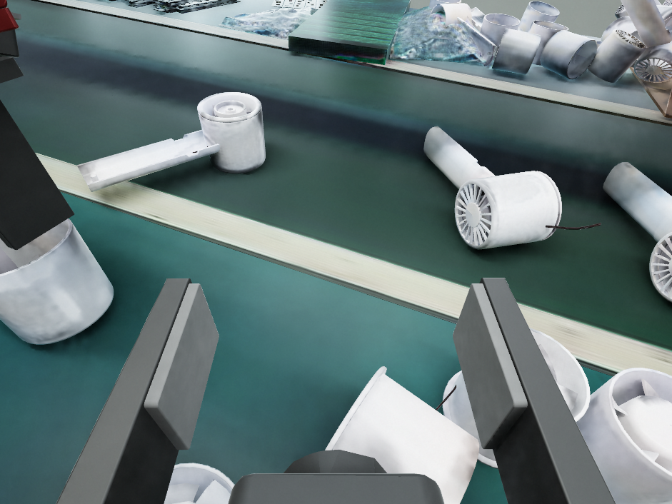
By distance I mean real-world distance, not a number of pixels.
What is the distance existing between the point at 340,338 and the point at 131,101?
41.6 cm

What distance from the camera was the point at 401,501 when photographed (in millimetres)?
39

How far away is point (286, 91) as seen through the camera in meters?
0.514

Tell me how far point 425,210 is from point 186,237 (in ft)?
0.680

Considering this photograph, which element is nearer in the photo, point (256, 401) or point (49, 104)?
point (256, 401)

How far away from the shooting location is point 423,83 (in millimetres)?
561

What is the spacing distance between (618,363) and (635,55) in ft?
1.802

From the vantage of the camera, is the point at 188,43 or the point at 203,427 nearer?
the point at 203,427

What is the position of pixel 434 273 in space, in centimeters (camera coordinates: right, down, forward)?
(7.6, 1.6, 29.2)

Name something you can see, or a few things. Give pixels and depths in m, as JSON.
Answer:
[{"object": "white fan housing", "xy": [513, 212], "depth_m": 0.275}]

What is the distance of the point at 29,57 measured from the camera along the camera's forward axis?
1.785 feet

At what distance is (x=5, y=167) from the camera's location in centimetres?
15.2

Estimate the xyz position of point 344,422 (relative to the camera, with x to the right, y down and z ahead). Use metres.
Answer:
(0.003, 0.069, 0.153)

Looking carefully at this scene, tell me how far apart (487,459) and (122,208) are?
1.047 feet

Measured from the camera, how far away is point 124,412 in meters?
0.080

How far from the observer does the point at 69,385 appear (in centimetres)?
21.1

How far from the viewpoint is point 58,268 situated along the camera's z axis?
0.661ft

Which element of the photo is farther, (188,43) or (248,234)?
(188,43)
